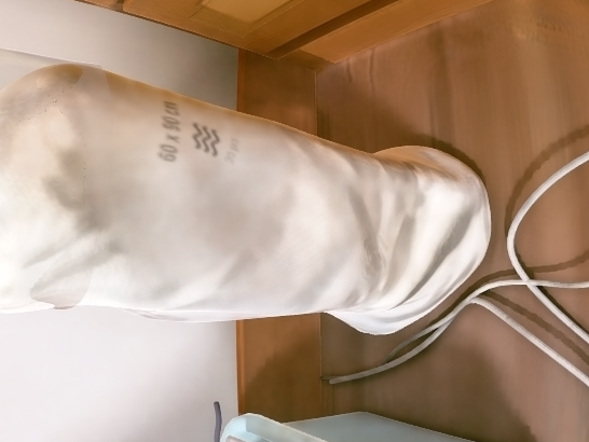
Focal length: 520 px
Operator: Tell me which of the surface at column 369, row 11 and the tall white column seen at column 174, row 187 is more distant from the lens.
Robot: That would be the surface at column 369, row 11.
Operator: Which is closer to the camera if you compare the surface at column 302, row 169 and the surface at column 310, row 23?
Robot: The surface at column 302, row 169 sits closer.
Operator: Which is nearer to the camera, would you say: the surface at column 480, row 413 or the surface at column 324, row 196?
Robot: It's the surface at column 324, row 196.
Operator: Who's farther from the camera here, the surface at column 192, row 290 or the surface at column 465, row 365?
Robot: The surface at column 465, row 365 is further.
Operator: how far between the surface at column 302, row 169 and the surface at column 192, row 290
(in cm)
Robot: My estimate is 11 cm.
